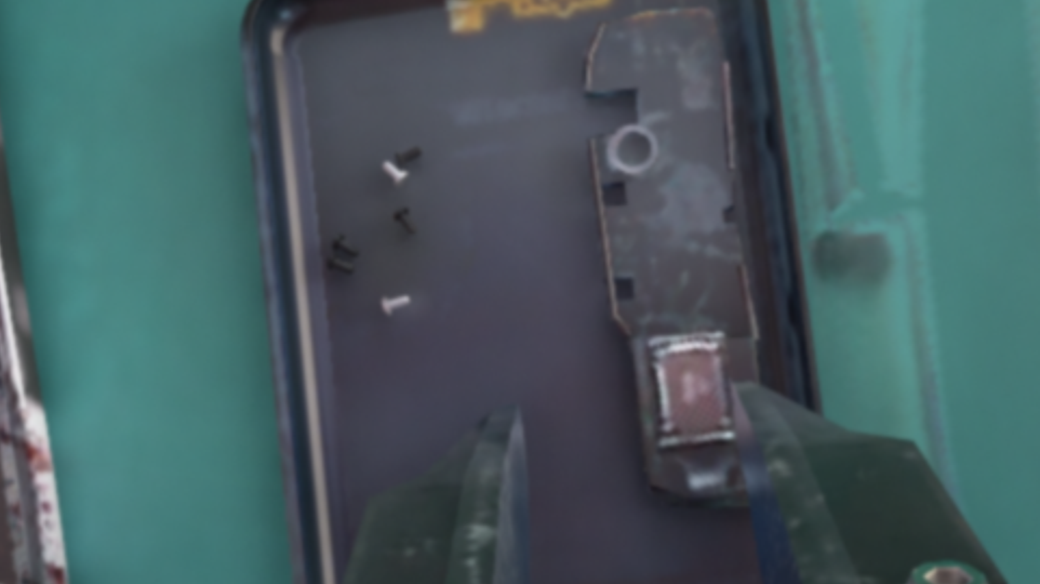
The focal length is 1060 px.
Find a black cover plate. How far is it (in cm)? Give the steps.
Location: (686, 351)
Edges: (647, 13), (702, 507)
Apparent span = √((702 - 647)² + (507 - 13)²) = 497 px
True span ≈ 7.3 cm
Distance from the camera = focal length · true span / apparent span = 1060 · 7.3 / 497 = 15.6 cm
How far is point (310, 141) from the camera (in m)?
0.162
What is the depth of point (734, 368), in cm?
15.1
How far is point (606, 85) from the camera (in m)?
0.156
